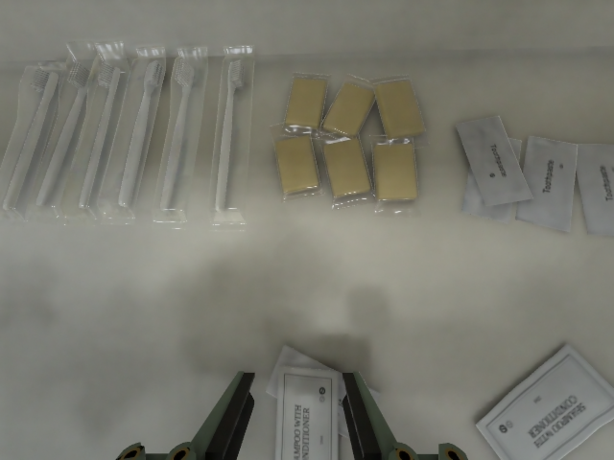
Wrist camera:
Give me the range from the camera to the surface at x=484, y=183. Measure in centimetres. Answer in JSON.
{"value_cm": 16.4}
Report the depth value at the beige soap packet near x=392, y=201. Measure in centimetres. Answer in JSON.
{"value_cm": 16.4}
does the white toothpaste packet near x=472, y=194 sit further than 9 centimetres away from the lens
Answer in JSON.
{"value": true}
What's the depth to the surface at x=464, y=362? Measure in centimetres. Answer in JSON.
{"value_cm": 14.5}
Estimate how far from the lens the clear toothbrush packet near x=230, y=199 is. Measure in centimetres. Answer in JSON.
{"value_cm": 17.0}
